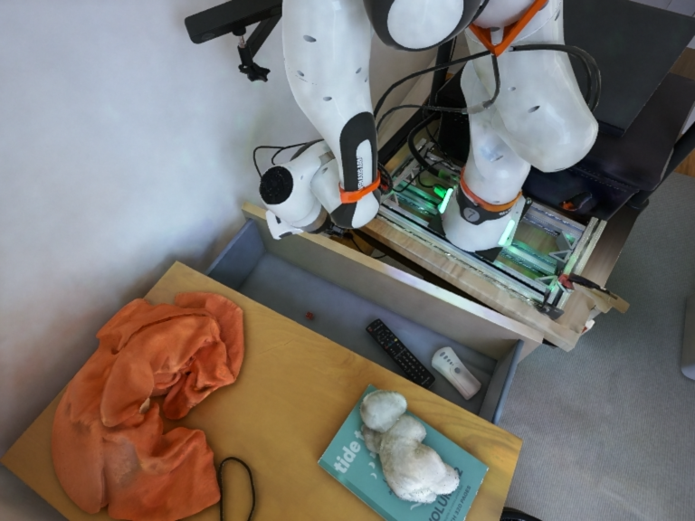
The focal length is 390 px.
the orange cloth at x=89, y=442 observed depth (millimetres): 597
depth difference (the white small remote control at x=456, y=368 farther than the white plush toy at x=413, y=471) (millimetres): 374
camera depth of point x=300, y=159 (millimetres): 694
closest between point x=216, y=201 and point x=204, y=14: point x=204, y=14
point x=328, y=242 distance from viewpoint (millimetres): 980
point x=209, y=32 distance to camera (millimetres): 634
